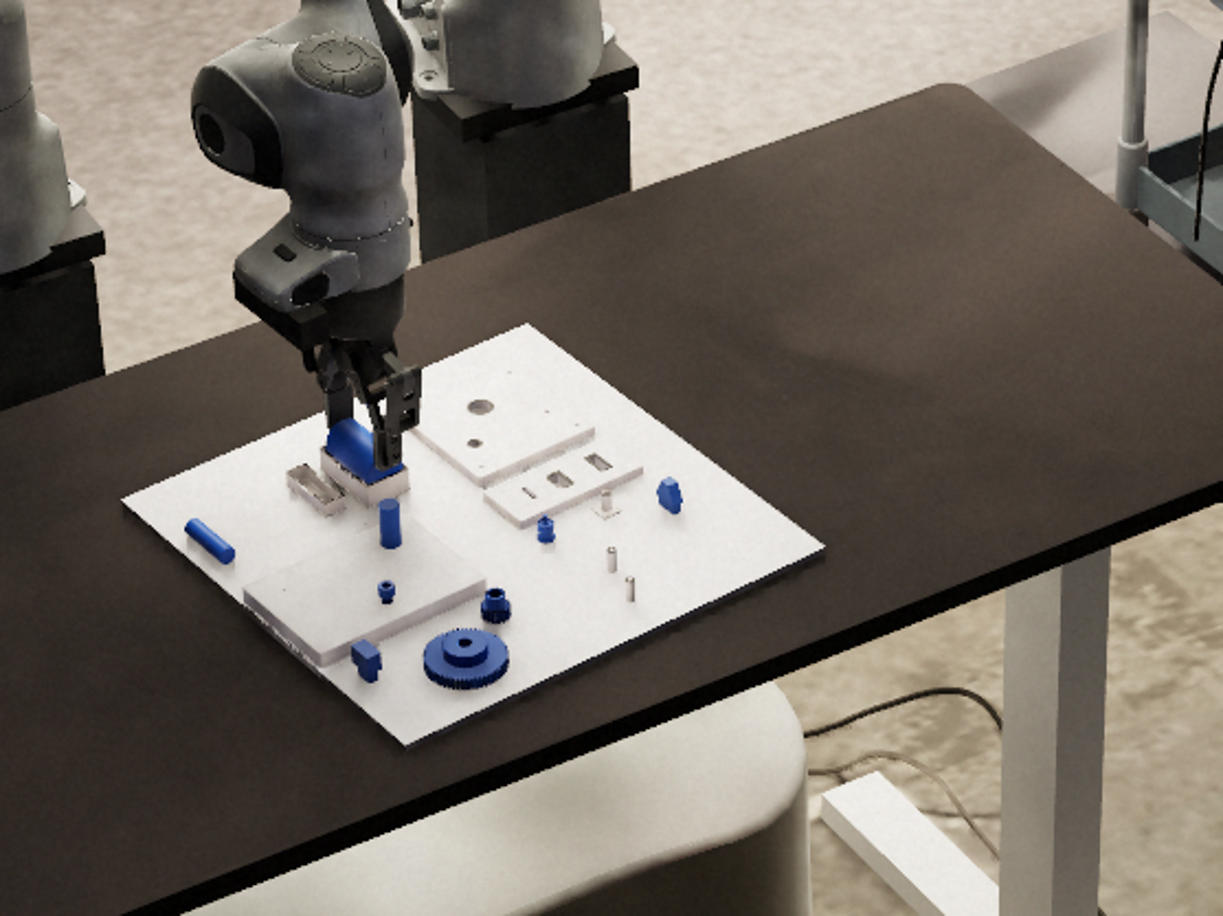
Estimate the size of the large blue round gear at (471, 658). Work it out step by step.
Actual size ≈ 6.2 cm
Edge pixels: (423, 658), (509, 658)
Apparent size = 509 - 423 = 86 px
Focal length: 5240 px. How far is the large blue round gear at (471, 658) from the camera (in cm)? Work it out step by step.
Distance from the camera = focal length * actual size / apparent size = 5240 * 6.2 / 86 = 377.8 cm
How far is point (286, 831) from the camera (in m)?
3.692
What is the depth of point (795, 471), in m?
4.019
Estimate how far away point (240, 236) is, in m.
5.745
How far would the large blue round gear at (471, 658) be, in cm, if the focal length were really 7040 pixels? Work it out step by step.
Distance from the camera = focal length * actual size / apparent size = 7040 * 6.2 / 86 = 507.5 cm
